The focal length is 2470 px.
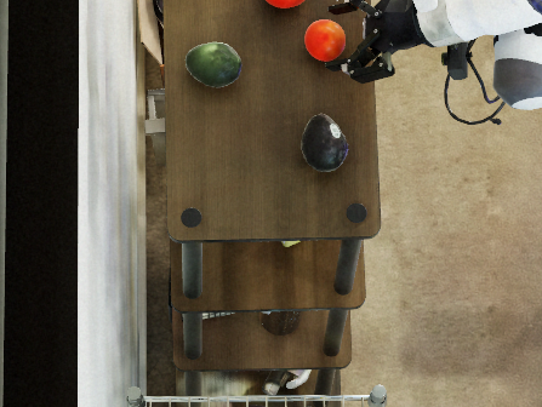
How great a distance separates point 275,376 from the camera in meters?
4.387

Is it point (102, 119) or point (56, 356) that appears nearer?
point (56, 356)

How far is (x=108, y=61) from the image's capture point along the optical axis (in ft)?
13.262

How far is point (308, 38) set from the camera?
11.311ft

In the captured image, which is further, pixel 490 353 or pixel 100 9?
pixel 490 353

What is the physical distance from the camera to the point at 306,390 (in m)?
4.410

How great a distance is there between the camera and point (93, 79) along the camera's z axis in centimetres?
369.1

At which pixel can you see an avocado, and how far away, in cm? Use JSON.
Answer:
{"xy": [217, 72], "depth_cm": 341.3}

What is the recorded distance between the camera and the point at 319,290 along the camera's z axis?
374.1cm

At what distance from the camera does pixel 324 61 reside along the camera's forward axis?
3.466 metres

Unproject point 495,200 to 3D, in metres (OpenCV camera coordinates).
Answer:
(0.447, -0.006, 4.917)

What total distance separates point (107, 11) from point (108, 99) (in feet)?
0.481

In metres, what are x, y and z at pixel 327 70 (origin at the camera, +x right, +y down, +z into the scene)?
(0.080, -0.187, 3.480)

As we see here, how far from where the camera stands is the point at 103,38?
3.933 meters

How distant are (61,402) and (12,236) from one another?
169 mm

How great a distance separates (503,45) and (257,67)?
1.192 feet

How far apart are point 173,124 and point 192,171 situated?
0.075 m

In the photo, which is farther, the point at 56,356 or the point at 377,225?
the point at 377,225
